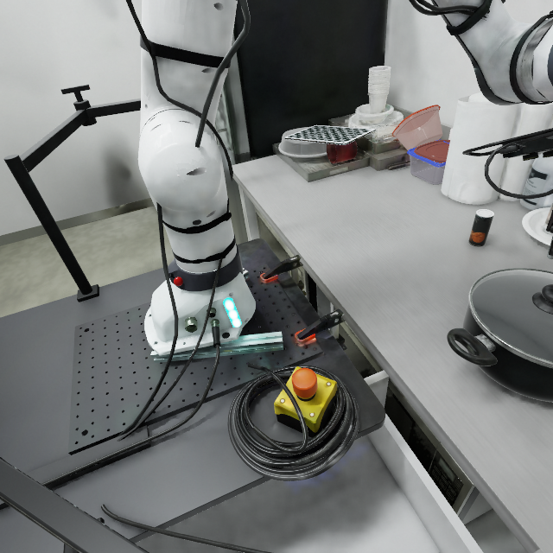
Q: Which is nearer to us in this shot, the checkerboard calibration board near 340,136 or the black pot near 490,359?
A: The black pot
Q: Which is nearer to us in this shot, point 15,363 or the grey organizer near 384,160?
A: Point 15,363
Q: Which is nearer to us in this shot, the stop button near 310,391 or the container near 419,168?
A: The stop button
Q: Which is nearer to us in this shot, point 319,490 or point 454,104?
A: Point 319,490
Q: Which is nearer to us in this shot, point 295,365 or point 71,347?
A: Point 295,365
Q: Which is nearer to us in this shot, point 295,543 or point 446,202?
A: Point 295,543
